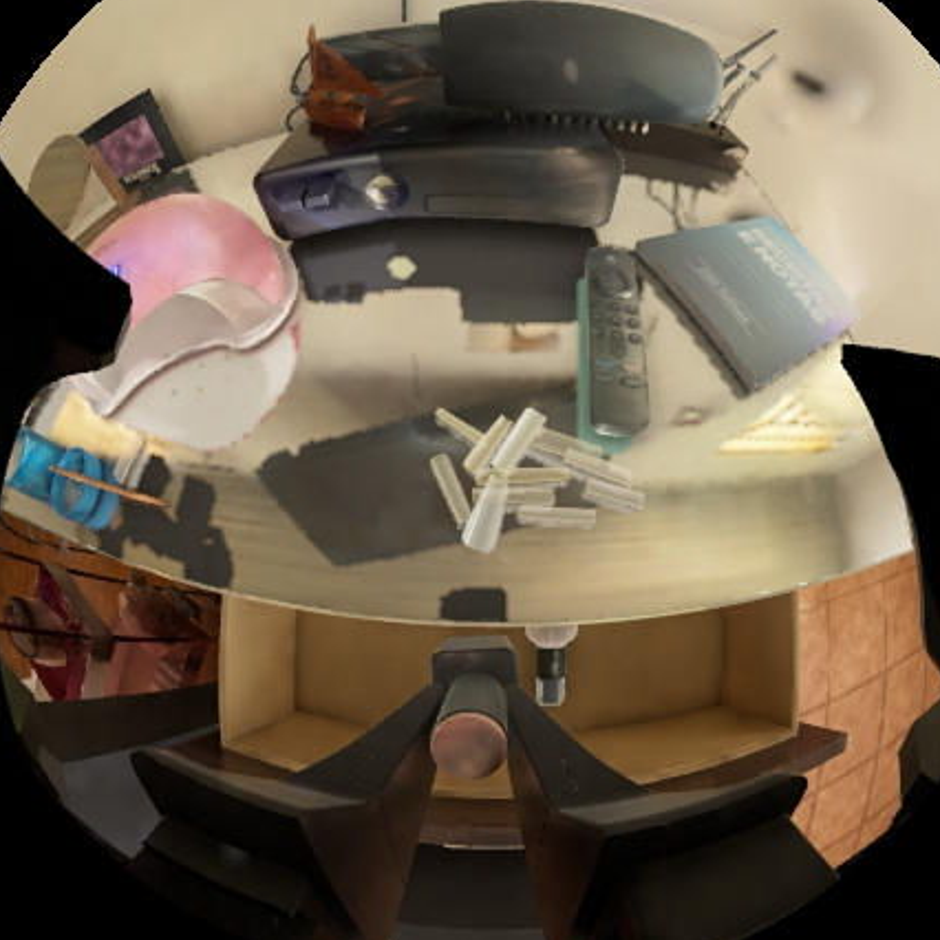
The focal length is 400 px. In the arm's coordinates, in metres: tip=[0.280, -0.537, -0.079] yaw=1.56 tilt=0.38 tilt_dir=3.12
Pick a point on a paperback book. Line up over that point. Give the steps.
Paperback book: pixel (742, 265)
Where the gripper would land: (471, 690)
Gap right in the picture ≈ 0.221 m
Gap up in the picture ≈ 0.265 m
Picture right, in the arm's axes = (cos(yaw), sin(yaw)) = (cos(1.56), sin(1.56)) = (0.011, 1.000)
Picture up, in the arm's axes = (-sin(yaw), cos(yaw)) = (-1.000, 0.011)
Move = gap right × picture right + gap up × picture up = 0.221 × (0.011, 1.000) + 0.265 × (-1.000, 0.011) = (-0.263, 0.224) m
Target = tip + move = (0.280, -0.537) + (-0.263, 0.224) = (0.017, -0.313) m
Length of the move = √((-0.263)² + 0.224²) = 0.345 m
Lined up before moving (within 0.02 m)? 0.345 ≥ 0.02, so no
